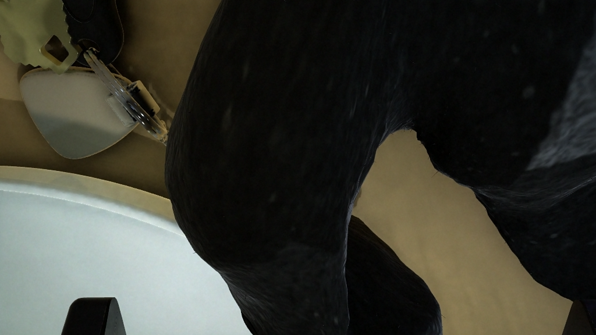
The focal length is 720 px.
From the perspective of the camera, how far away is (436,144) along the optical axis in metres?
0.137

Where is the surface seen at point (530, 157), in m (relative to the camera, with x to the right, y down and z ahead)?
(0.042, -0.002, 0.128)

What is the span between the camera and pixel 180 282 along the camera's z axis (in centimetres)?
21.8

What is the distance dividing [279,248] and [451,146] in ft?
0.132

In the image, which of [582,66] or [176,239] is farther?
[176,239]

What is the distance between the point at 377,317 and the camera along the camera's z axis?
5.48 inches

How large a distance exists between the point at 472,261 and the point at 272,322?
85mm

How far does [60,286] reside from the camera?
22.9 centimetres

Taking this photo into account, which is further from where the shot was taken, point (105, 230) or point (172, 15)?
point (105, 230)

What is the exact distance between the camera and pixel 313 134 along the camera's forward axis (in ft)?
0.351

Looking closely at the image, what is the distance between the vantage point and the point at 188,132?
128 mm

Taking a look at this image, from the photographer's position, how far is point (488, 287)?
0.205 metres

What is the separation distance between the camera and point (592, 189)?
14.7 centimetres

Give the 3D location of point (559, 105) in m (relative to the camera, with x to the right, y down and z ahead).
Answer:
(0.045, -0.011, 0.124)

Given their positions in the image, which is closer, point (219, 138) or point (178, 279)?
point (219, 138)

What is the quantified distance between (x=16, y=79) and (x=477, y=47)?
0.132m

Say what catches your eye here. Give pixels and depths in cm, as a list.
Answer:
- keys (96, 96): 18.4 cm

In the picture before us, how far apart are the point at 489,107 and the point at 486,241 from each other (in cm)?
8.1
